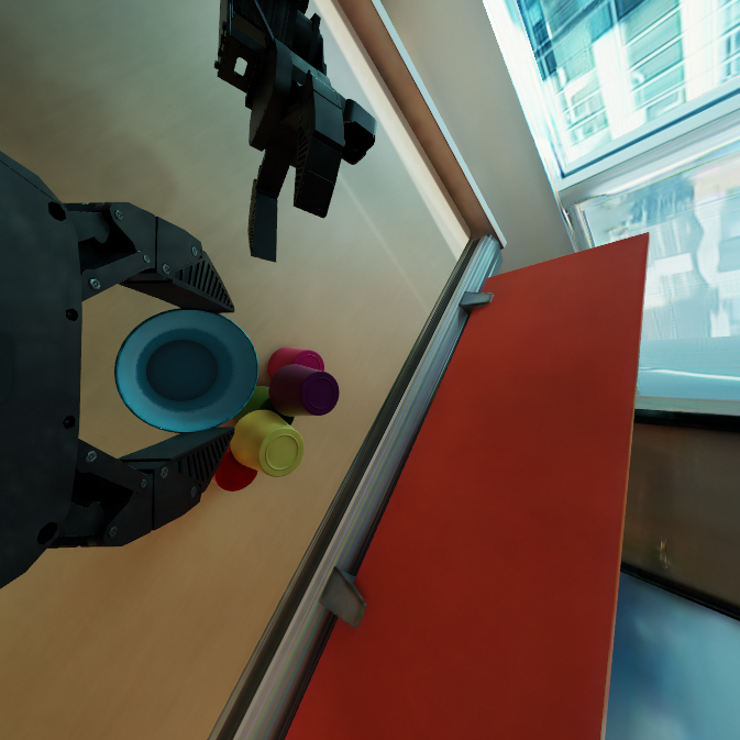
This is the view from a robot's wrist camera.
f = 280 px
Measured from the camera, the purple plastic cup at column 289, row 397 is 13.5 inches away.
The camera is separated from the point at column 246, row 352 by 7.6 inches.
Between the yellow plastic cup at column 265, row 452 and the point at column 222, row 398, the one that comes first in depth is the point at column 222, row 398.
